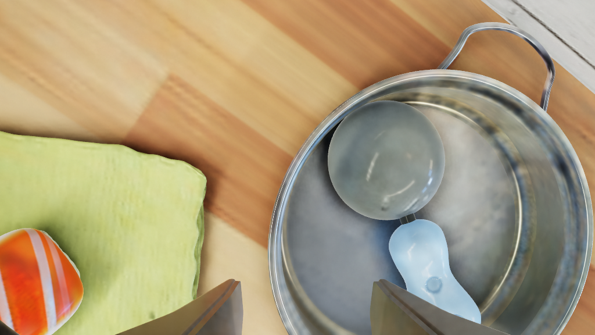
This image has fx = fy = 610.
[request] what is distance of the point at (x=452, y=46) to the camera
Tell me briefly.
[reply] The point at (x=452, y=46) sits about 19.9 cm away.
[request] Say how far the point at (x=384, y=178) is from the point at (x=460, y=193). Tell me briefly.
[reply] It comes to 4.0 cm.
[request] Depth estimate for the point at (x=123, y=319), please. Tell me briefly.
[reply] Around 18.2 cm.
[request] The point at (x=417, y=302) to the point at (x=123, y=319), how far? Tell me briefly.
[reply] About 10.9 cm, straight-line.
